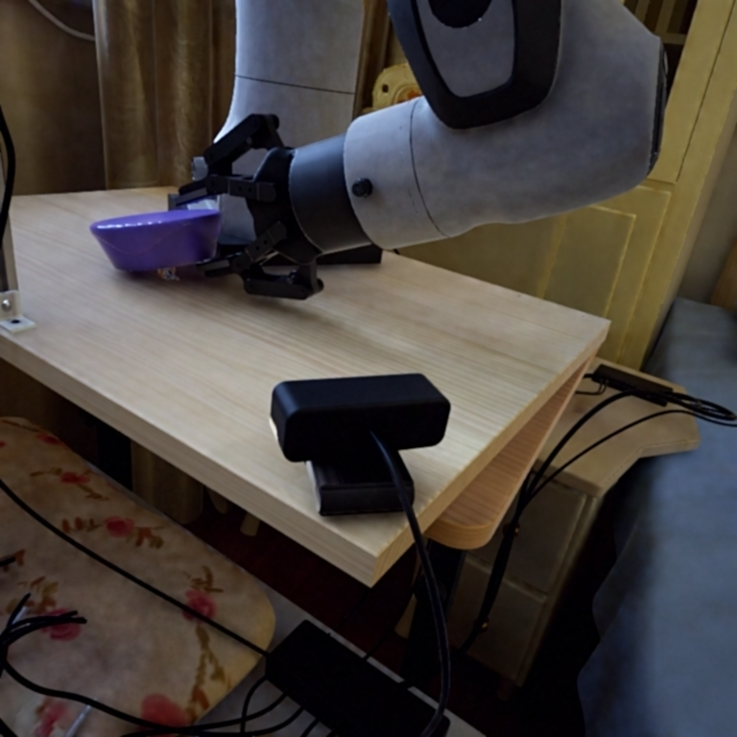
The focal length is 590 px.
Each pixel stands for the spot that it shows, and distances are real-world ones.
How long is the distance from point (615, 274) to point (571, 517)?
0.795 meters

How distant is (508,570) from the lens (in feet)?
2.761

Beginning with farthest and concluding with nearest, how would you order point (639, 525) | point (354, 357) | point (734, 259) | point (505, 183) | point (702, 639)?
point (734, 259) → point (639, 525) → point (702, 639) → point (354, 357) → point (505, 183)

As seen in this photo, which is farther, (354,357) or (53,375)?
(354,357)

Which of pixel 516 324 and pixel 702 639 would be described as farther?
pixel 702 639

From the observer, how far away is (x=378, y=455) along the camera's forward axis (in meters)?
0.275

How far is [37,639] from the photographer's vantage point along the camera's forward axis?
444 millimetres

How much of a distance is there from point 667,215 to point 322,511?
4.242ft

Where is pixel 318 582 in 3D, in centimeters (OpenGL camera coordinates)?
(-9.7, -40.9, -113.7)

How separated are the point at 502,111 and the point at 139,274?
325mm

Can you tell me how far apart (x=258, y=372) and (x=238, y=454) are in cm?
8.8

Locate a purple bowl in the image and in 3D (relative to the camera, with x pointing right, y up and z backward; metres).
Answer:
(128, 247), at (-0.183, 0.093, -0.453)

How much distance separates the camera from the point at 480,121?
12.39 inches

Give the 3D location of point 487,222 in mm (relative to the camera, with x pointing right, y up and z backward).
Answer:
(75, 91, -370)

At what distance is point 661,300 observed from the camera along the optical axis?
1344 mm

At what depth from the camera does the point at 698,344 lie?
129.7 centimetres

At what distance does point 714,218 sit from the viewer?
1572 mm

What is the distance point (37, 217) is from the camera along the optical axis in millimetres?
602
